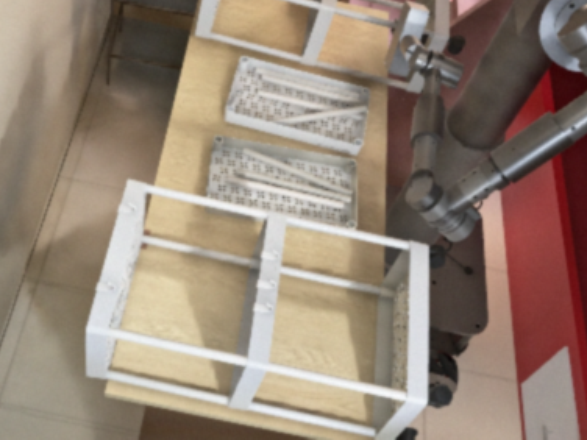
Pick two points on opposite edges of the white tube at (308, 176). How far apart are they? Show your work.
Actual span ≈ 26.1 cm
Edge pixels: (243, 150), (351, 194)
Span in the image = sqrt((351 - 243)^2 + (194 - 150)^2) = 117 px
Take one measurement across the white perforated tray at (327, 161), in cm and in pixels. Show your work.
Actual span ≈ 33.6 cm
Edge pixels: (209, 168), (357, 194)
Span in the image = sqrt((357 - 209)^2 + (194 - 168)^2) = 150 px
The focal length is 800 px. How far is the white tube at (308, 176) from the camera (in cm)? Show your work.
Distance from the camera = focal length * actual span / span in the image = 800 * 26.1 / 117 = 178.5 cm
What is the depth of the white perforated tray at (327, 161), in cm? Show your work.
Distance from the camera = focal length * actual span / span in the image = 800 * 33.6 / 150 = 179.2 cm
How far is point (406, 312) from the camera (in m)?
1.544
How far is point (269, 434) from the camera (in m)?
1.562
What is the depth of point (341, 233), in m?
1.506
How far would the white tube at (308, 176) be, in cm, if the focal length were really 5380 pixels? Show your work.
Distance from the camera = focal length * actual span / span in the image = 5380 * 26.1 / 117 = 1200.2 cm
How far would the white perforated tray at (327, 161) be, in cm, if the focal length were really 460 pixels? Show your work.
Distance from the camera = focal length * actual span / span in the image = 460 * 33.6 / 150 = 103.0 cm
